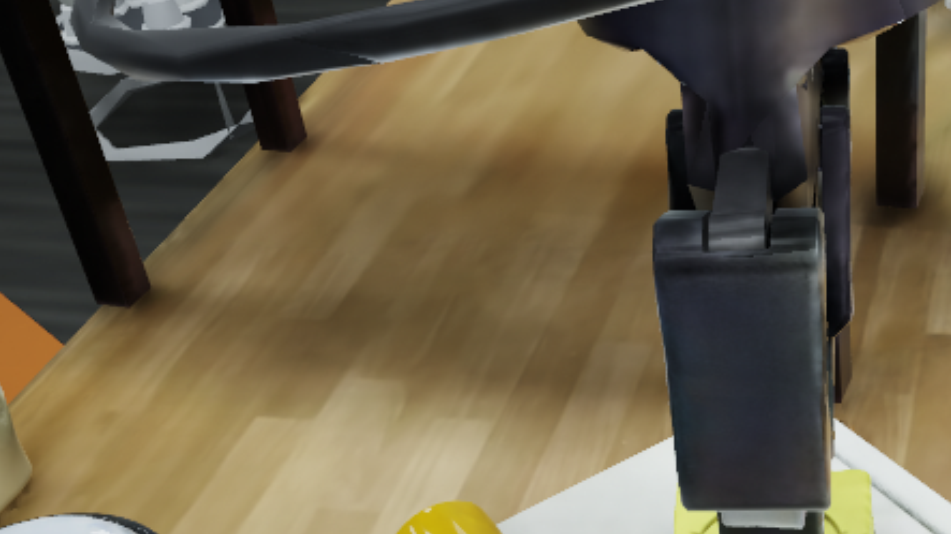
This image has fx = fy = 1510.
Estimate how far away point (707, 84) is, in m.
0.26
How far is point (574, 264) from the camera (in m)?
0.73
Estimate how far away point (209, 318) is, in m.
0.72
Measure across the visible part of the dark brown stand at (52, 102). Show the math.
Real span ~ 2.6 cm
Opposite edges: (23, 113), (81, 92)
Apparent span = sqrt((81 - 23)**2 + (113 - 92)**2) = 62 px
